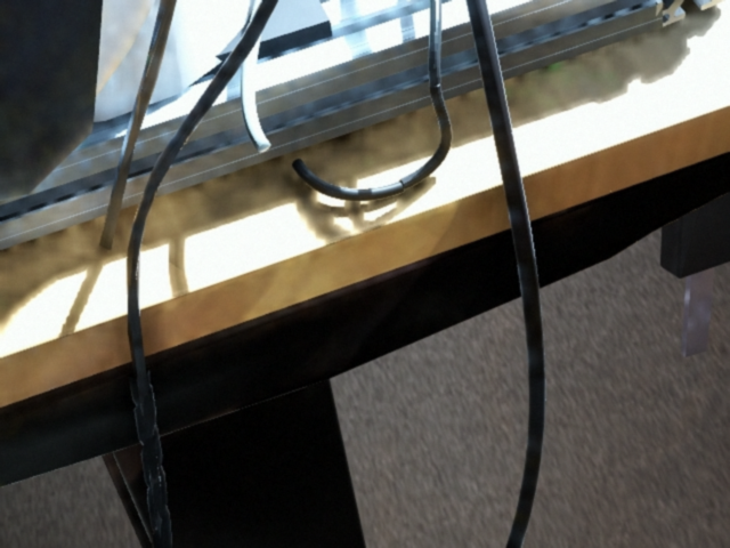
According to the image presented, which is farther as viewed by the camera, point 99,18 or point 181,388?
point 181,388

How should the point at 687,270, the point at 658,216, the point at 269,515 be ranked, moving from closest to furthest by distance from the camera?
1. the point at 658,216
2. the point at 269,515
3. the point at 687,270

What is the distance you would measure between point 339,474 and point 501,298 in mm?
139

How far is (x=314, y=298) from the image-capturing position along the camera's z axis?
1.906 ft

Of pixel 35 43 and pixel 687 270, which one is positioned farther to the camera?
pixel 687 270

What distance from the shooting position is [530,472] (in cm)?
68.3

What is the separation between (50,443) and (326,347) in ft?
0.387

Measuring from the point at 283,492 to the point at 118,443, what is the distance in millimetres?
119

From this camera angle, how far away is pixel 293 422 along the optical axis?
2.178ft

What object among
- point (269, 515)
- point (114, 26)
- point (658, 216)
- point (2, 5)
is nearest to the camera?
point (2, 5)

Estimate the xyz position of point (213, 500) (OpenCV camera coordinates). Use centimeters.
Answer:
(-7.0, 10.6, 68.1)

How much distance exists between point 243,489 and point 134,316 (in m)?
0.172

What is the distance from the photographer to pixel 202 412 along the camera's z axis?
2.001 ft

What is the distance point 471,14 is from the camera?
21.12 inches

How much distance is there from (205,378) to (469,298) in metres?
0.116

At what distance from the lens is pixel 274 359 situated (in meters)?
0.597

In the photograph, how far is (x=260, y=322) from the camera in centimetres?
57.6

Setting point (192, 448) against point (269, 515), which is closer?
point (192, 448)

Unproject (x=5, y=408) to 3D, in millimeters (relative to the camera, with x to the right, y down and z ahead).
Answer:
(-139, 52, 563)

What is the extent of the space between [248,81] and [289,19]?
1.76 inches

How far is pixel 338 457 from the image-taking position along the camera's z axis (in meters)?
0.696

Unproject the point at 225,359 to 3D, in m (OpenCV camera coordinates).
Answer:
(-0.056, 0.034, 0.583)

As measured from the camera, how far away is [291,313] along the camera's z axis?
1.896 ft
